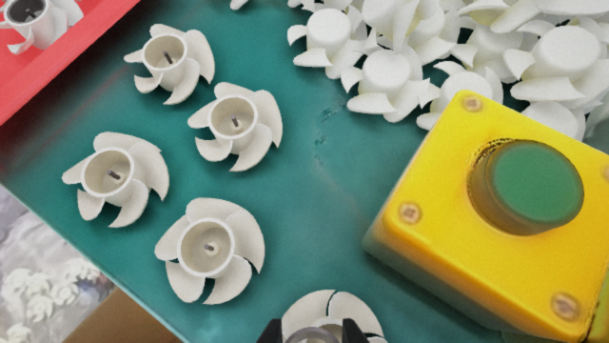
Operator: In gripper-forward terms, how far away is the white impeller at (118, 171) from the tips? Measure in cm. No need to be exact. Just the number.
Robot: 8
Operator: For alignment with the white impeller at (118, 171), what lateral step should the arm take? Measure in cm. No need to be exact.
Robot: left: 10
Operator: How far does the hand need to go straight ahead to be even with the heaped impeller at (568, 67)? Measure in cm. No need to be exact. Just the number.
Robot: 7
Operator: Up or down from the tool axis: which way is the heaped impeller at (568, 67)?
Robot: up
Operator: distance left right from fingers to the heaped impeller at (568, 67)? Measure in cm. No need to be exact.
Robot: right: 11
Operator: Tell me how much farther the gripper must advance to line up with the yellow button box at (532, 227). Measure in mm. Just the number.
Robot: 6
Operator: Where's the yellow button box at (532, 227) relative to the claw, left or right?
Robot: right
